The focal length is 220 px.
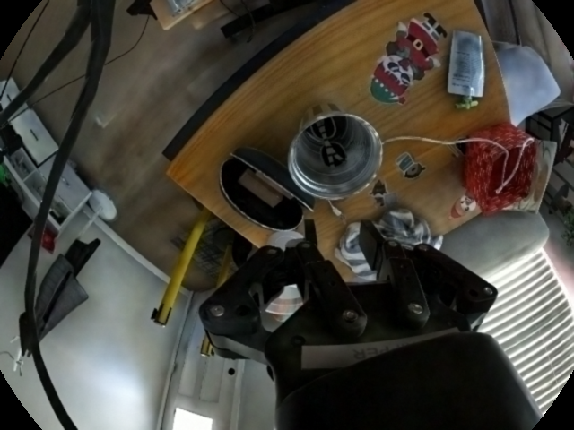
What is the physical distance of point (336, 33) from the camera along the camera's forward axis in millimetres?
220

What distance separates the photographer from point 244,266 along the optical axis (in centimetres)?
10.3

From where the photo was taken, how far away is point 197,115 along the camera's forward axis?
798 millimetres

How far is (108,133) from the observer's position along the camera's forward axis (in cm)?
121.6

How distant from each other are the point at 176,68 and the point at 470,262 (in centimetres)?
199.8

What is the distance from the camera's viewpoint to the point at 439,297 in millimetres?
98

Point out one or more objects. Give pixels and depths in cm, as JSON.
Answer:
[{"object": "wooden block", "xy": [254, 186], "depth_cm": 35.4}]

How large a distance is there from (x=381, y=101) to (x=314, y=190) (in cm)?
17.5

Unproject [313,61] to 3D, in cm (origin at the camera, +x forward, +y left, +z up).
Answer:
(24.9, -3.5, 20.4)

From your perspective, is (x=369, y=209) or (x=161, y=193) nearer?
(x=369, y=209)

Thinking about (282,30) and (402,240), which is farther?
(282,30)

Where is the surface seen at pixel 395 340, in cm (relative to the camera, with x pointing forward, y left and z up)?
(6.0, -3.6, -4.2)

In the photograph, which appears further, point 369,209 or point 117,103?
point 117,103

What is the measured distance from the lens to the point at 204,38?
876mm

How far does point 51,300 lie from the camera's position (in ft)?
2.915

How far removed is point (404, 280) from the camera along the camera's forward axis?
0.269 feet

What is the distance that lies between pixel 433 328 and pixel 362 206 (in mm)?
359

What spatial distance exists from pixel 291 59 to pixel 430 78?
20.5cm
